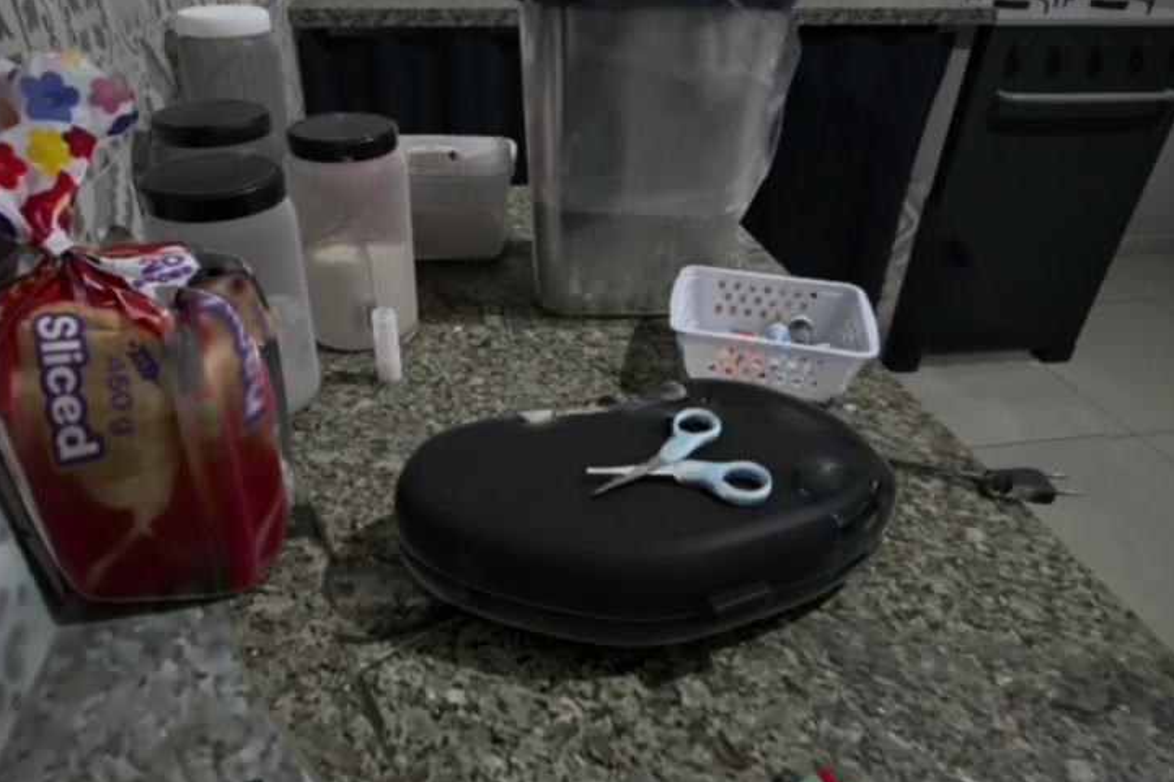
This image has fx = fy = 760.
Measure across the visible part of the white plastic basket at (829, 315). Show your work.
True size ≈ 14.9 cm
Edge pixels: (668, 323), (878, 348)
Size in the image = √((878 - 668)² + (348 - 323)²) = 211 px
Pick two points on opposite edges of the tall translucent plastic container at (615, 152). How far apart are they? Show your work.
True size ≈ 22.8 cm
Edge pixels: (526, 138), (782, 119)
Size in the image = √((782 - 526)² + (138 - 119)²) = 257 px
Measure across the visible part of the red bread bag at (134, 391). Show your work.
True size ≈ 29.3 cm
Edge pixels: (36, 50), (194, 597)
Size in the image = √((194 - 36)² + (597 - 50)²) = 569 px
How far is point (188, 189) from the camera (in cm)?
46.3
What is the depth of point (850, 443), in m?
0.423
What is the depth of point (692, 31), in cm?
56.5
